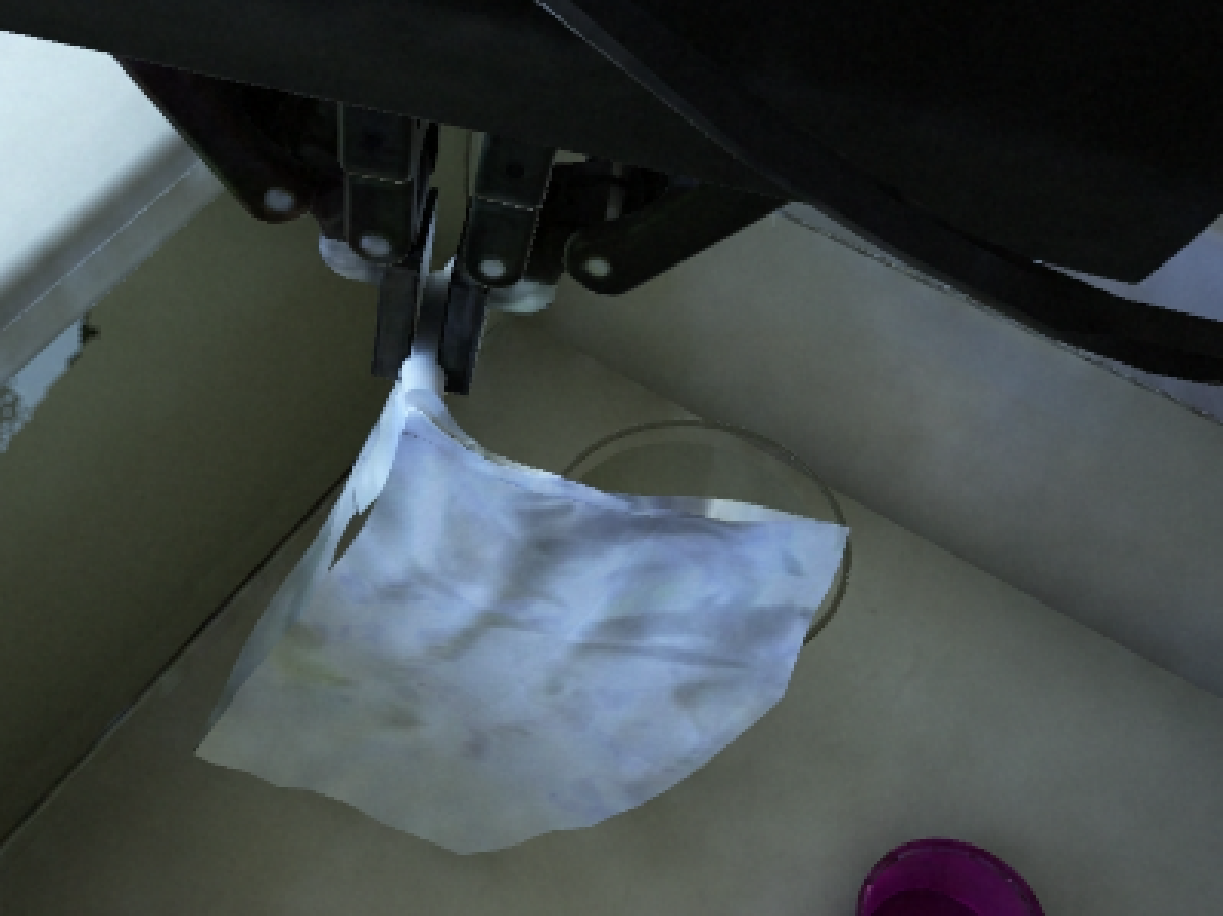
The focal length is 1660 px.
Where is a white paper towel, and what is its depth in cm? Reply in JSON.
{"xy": [501, 700], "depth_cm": 40.9}
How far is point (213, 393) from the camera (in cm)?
52.2
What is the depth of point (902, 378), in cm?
58.7
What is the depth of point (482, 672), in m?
0.403
